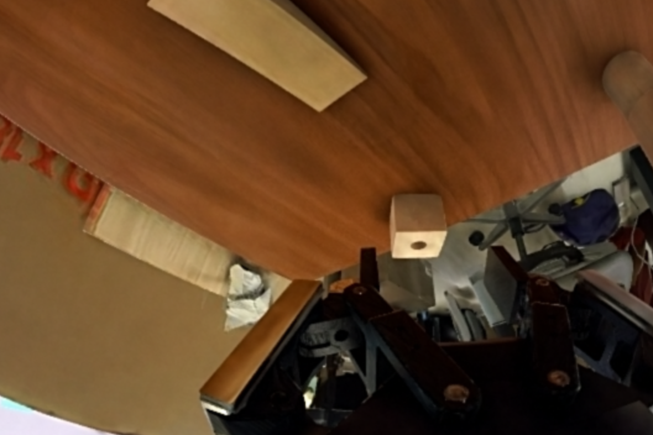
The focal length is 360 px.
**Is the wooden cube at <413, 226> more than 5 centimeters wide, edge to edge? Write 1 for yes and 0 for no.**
0

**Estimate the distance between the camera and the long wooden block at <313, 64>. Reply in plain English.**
13.5 centimeters, roughly.

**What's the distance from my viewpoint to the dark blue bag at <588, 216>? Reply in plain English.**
135.0 centimeters, roughly.

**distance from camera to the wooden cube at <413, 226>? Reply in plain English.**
Depth: 20.0 centimeters.

